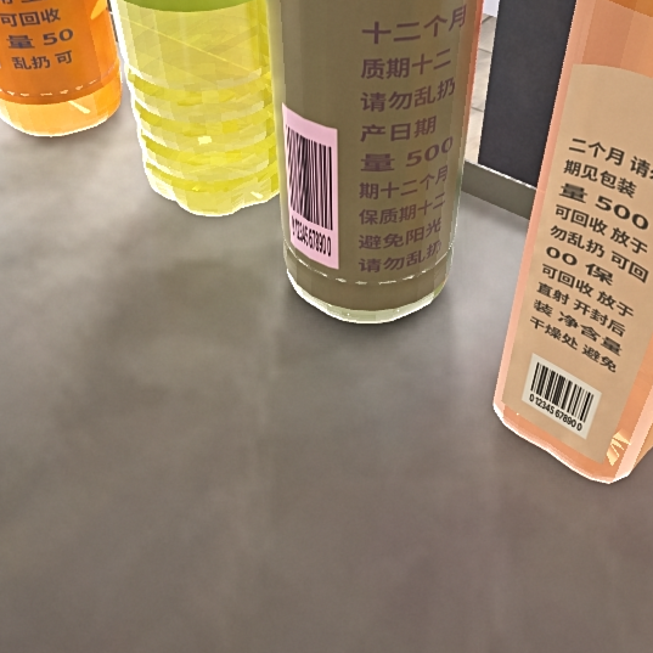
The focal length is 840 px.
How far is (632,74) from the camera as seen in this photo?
0.573 feet

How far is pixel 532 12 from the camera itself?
71.8 cm

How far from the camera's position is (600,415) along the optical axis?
0.238m

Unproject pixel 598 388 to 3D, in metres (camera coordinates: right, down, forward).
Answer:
(0.076, 0.017, 0.232)

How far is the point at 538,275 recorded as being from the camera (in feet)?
0.740

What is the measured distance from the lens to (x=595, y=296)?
21.5 centimetres

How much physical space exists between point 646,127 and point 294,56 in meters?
0.107

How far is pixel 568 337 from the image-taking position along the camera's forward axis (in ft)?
0.754

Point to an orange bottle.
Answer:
(49, 34)

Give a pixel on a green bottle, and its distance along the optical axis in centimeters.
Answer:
[395, 142], 25.3 centimeters

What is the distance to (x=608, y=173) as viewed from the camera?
0.192 metres

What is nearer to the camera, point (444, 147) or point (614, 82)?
point (614, 82)

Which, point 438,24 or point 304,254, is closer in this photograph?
point 438,24

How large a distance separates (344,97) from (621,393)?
0.374 feet

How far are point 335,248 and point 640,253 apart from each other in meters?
0.113

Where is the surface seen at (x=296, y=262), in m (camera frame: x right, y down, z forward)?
(-0.011, -0.023, 0.306)

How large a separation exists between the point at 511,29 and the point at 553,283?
58.3cm

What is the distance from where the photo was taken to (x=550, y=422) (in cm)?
25.5
